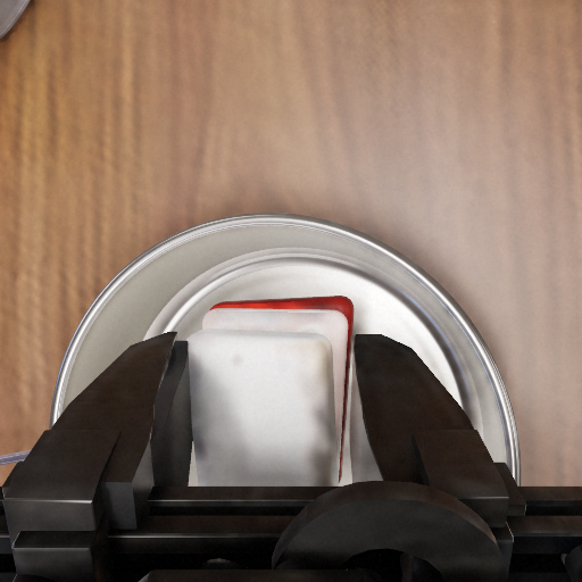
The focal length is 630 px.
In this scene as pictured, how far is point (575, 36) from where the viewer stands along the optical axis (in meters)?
0.144

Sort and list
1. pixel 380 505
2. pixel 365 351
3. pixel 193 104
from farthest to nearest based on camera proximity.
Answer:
pixel 193 104
pixel 365 351
pixel 380 505

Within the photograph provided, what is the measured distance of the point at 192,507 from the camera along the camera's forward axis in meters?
0.093

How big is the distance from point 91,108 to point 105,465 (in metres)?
0.120

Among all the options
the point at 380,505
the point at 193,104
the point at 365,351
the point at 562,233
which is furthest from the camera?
the point at 193,104

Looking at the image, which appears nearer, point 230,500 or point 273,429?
point 230,500

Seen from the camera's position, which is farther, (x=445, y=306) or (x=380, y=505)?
(x=445, y=306)

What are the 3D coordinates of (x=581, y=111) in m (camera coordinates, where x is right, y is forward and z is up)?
(0.066, 0.144, 0.041)

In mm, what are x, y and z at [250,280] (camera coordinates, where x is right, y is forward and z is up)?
(-10, 162, 3)

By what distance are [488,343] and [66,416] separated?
96 mm

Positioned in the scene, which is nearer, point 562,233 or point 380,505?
point 380,505

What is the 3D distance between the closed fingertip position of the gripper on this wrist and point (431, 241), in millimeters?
53

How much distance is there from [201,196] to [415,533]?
113 mm

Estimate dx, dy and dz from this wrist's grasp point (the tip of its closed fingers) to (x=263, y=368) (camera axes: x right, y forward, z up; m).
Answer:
(-0.001, -0.010, 0.004)

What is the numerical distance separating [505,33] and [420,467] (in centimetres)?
10.9

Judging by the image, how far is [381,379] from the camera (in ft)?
0.360

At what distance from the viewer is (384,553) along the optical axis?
8.7 cm

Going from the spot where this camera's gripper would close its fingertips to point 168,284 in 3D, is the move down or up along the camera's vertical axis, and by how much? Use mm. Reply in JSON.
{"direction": "up", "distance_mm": 21}

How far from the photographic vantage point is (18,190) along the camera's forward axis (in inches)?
7.13

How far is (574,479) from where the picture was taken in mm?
145

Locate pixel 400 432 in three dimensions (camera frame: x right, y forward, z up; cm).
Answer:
(1.7, 9.6, -2.1)

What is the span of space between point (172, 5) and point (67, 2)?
3.2 centimetres

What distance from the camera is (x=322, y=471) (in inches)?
4.76

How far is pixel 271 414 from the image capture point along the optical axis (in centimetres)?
12.2

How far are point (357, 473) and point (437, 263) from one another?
63mm

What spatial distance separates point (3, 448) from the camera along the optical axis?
183mm

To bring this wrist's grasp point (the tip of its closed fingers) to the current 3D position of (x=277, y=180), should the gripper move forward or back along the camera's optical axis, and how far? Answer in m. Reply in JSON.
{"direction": "forward", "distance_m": 0.030}
